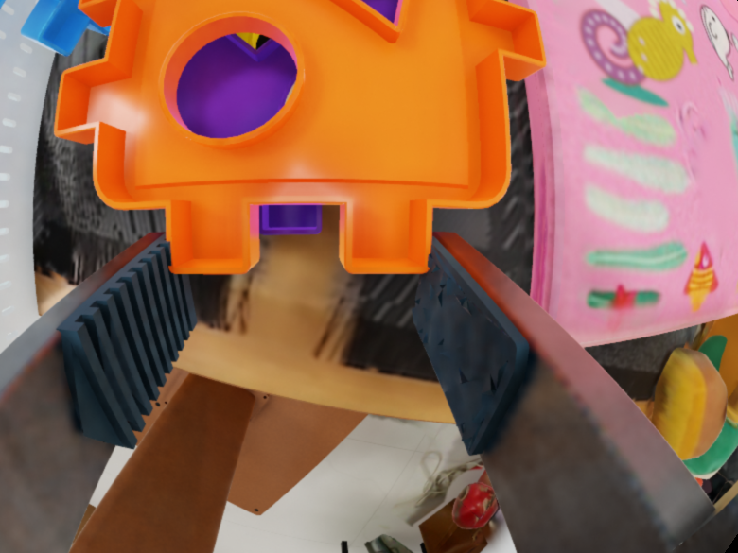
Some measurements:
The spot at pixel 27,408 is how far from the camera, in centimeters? Its depth is about 2.1 centimeters.
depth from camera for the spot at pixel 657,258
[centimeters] About 10.8 centimeters from the camera.
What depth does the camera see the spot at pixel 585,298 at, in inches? Looks like 4.5 inches.
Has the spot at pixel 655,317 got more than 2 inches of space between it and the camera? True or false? true
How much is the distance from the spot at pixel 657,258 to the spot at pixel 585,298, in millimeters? Roughly 43 millimeters.
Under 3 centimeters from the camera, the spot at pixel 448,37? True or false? false
